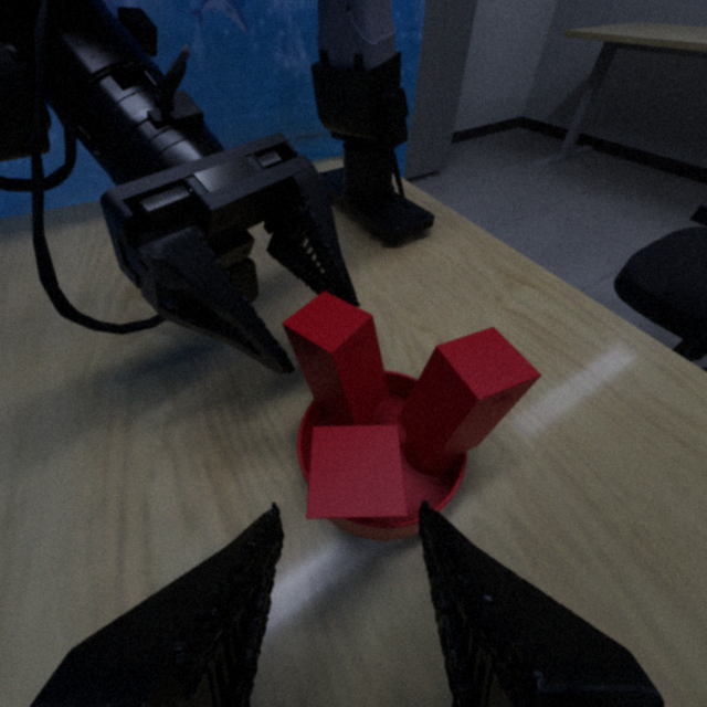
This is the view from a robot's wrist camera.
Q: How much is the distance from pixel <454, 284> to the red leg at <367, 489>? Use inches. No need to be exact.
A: 11 in or so.
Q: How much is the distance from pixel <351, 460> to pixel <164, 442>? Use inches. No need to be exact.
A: 7 in or so.
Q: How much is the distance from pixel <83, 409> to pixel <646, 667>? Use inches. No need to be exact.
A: 14 in or so.
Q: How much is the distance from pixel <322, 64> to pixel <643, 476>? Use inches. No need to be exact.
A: 17 in or so.
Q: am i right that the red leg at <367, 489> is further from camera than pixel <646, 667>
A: No.
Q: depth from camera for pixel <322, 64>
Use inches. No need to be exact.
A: Roughly 13 in from the viewpoint.
